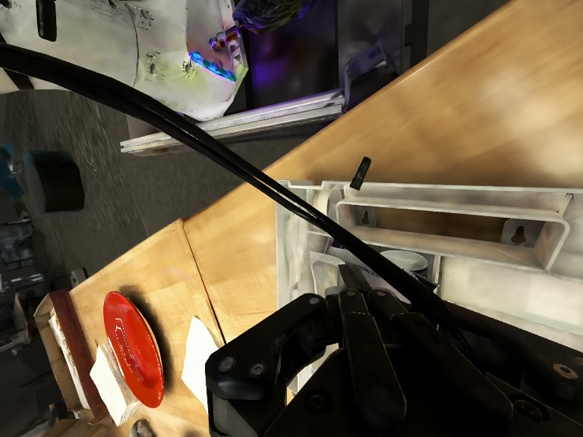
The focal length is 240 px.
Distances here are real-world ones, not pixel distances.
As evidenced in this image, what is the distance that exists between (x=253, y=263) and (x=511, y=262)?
0.234m

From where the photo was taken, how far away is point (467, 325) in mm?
94

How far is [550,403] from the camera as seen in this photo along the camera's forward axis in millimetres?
69

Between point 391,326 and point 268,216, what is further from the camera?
point 268,216

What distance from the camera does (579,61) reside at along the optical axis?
127mm

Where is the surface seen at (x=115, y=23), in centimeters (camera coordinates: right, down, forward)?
(-19.0, -21.0, 26.1)

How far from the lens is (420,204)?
0.150m

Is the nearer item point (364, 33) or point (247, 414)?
point (247, 414)

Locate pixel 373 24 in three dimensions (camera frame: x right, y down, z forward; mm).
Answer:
(102, -241, 301)

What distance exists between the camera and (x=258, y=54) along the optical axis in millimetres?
389

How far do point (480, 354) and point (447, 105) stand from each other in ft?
0.484

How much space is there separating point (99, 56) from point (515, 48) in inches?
14.30

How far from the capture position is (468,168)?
161 mm

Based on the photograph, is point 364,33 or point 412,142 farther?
point 364,33

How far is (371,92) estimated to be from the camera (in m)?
0.255

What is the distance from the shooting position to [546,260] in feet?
0.390

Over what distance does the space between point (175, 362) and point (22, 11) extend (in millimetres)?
521
